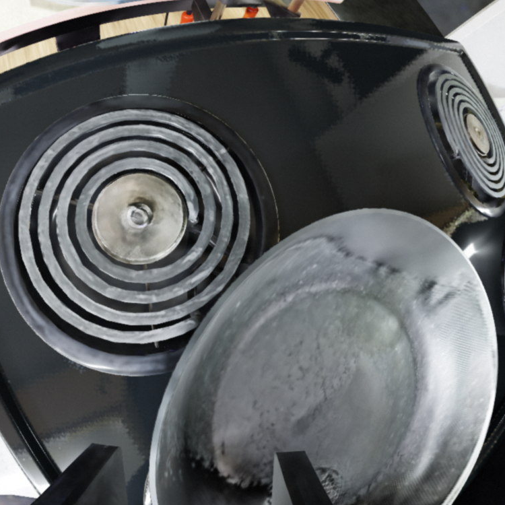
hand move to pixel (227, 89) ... Right 0.010 metres / up 0.205 metres / forward 0.130 metres
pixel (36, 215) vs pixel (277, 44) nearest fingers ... Pixel (36, 215)
